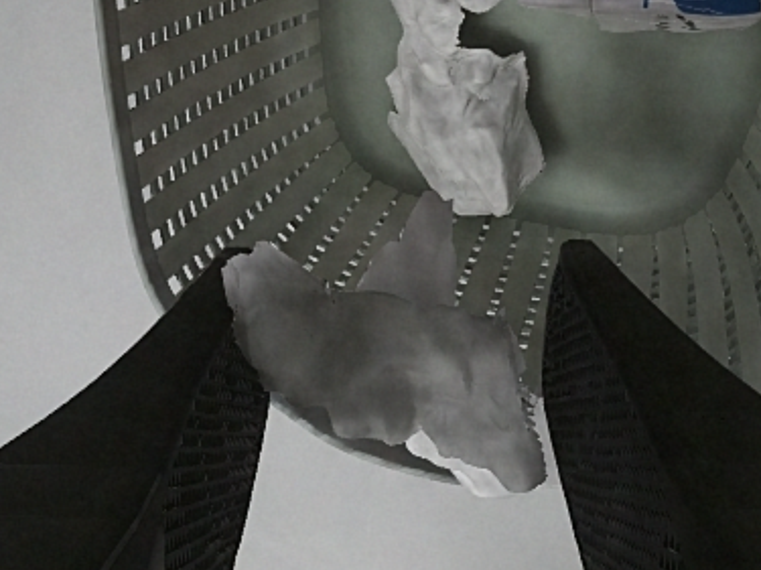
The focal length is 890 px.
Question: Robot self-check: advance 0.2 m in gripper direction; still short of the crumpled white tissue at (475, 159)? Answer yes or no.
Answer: no

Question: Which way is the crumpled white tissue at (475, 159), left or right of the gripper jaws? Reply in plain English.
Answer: My answer: right.

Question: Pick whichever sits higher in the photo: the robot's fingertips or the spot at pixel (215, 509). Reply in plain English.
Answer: In the photo, the robot's fingertips appear higher than the spot at pixel (215, 509).

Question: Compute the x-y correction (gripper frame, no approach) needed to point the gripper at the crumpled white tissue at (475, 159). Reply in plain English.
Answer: It's 0.020 m to the right and 0.036 m down.

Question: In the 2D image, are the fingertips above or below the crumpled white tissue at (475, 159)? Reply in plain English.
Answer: In the 2D image, the fingertips are below the crumpled white tissue at (475, 159).

